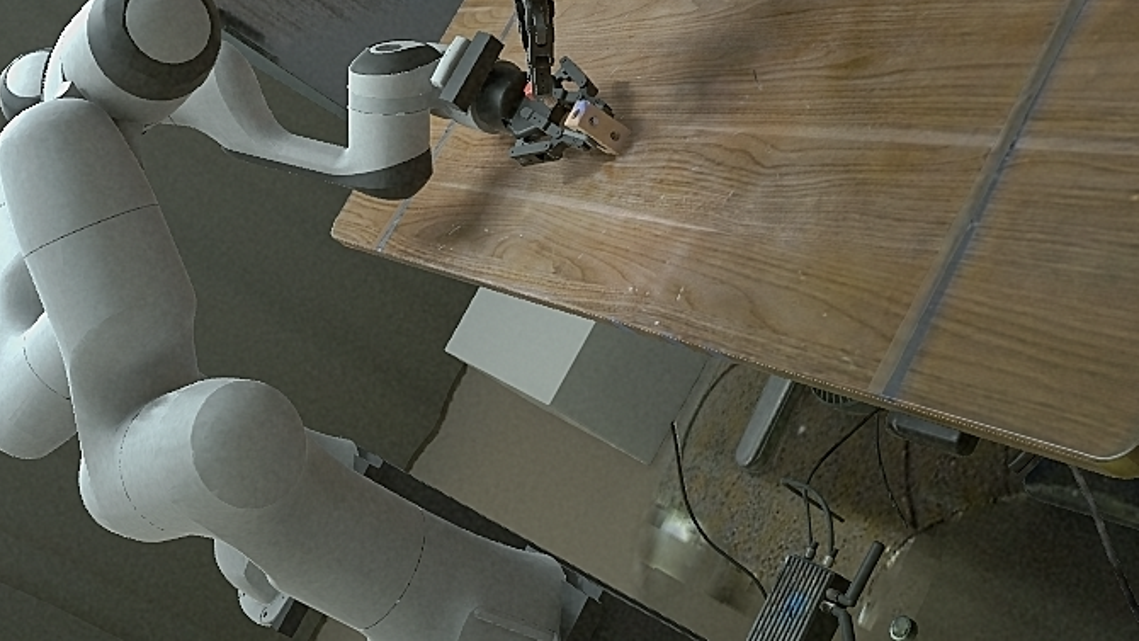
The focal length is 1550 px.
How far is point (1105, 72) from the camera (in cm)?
113.6
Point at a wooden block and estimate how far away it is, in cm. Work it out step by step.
Pixel: (616, 133)
Edge pixels: (572, 110), (623, 145)
Size in pixels = sqrt((623 - 572)**2 + (145 - 110)**2) = 62 px
Real size ~ 6.7 cm
Distance from the camera = focal length * real size / size in pixels = 1550 * 6.7 / 62 = 167.5 cm
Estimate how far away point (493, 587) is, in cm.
126.2
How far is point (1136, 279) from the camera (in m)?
1.01
